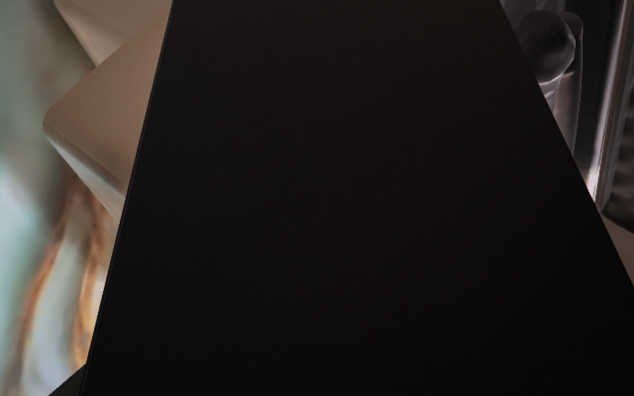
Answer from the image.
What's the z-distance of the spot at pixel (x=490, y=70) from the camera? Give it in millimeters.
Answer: 82mm.
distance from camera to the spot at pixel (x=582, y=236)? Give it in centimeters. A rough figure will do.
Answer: 6cm.
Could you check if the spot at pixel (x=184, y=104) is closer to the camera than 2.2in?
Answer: No.
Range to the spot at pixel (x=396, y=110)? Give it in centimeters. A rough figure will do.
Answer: 8cm.
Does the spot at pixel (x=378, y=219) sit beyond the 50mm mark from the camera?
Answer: Yes.
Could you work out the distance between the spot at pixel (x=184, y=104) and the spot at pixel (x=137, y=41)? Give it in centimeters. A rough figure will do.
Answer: 33cm.
